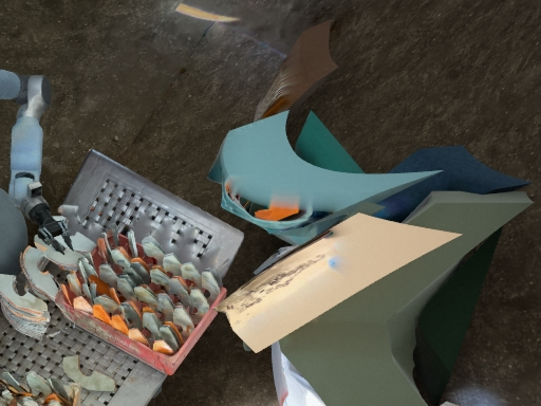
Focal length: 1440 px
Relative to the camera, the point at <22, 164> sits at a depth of 4.53 meters.
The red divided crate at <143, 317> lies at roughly 4.43 meters from the camera.
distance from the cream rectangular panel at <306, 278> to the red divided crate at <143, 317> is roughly 0.52 meters
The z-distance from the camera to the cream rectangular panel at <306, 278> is 4.44 meters.
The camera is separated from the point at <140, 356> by 4.52 meters.
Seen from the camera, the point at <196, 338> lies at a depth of 4.53 meters.
